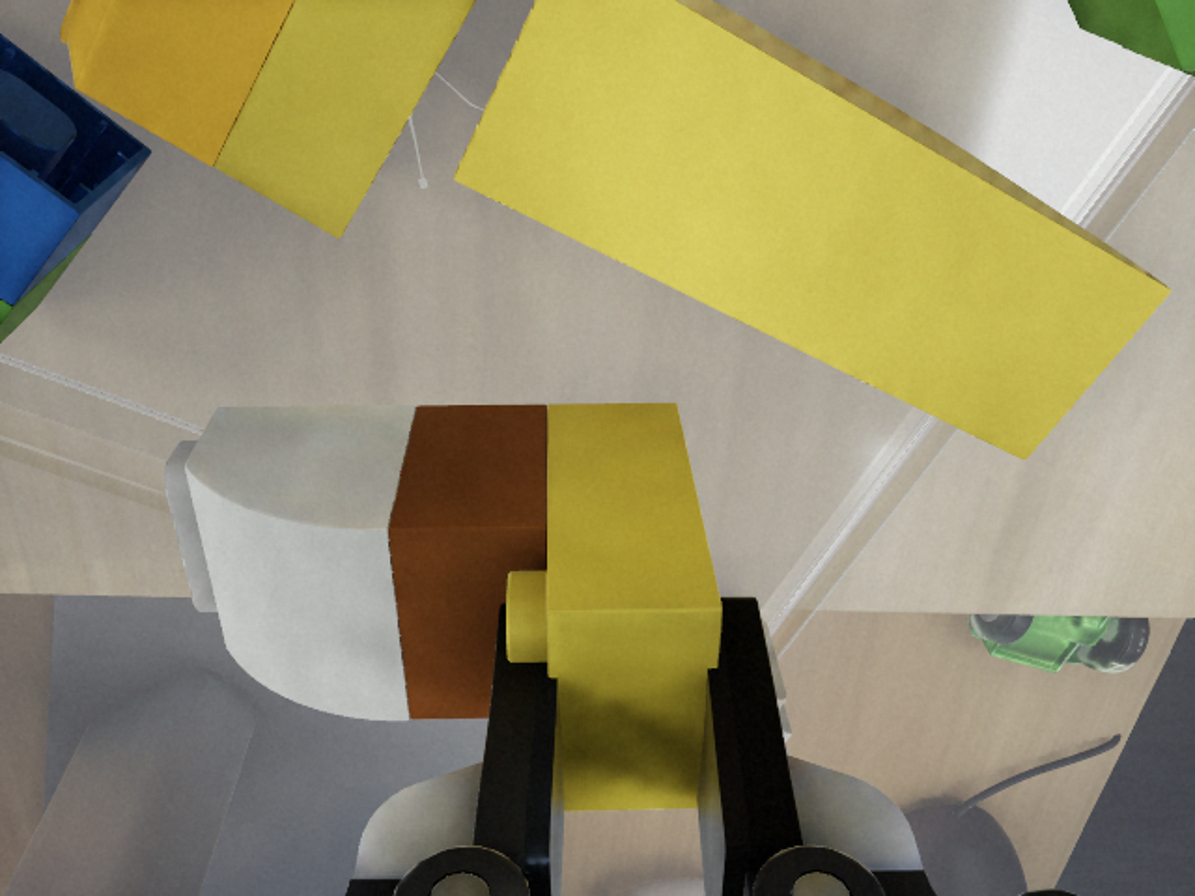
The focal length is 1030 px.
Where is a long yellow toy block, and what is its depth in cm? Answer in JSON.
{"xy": [654, 157], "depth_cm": 13.3}
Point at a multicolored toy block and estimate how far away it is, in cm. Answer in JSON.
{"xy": [305, 562], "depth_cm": 12.8}
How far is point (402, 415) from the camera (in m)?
0.15
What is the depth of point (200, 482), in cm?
13.3
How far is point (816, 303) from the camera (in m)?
0.14
